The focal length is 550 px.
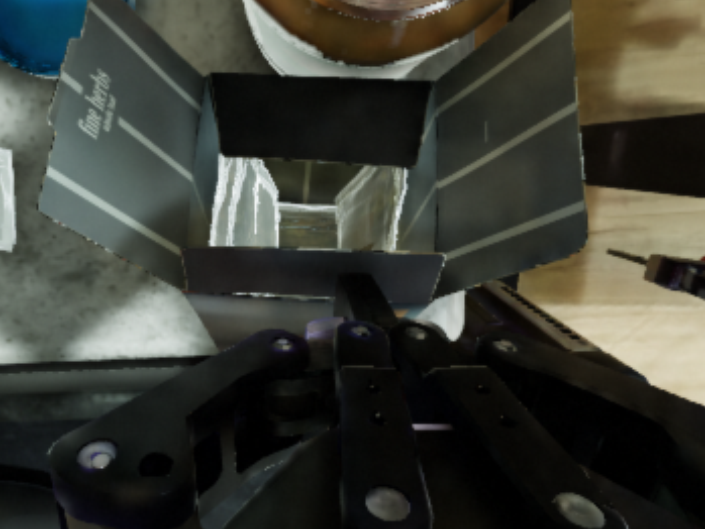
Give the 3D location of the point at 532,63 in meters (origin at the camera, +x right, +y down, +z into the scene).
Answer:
(0.050, -0.058, 0.180)

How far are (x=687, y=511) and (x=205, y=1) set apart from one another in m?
0.311

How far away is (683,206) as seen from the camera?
1289 mm

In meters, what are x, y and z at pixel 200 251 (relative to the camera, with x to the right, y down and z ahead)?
(-0.044, -0.003, 0.153)

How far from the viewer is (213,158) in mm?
238

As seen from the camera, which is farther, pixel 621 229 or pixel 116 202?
pixel 621 229

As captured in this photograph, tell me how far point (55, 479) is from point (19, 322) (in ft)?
1.005

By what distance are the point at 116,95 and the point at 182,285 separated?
63 millimetres

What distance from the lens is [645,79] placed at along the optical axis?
1.228 metres

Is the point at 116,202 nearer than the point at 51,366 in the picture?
Yes

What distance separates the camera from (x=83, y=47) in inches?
5.88

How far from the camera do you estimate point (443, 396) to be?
0.100 metres

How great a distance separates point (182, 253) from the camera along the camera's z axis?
6.06 inches

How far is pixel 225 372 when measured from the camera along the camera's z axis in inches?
4.08

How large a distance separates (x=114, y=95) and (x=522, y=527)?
0.151 m

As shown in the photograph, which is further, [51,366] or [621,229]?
[621,229]

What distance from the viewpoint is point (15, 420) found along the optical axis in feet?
0.959

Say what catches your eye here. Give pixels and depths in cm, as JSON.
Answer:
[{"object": "open tea box", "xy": [106, 110], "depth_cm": 15.5}]
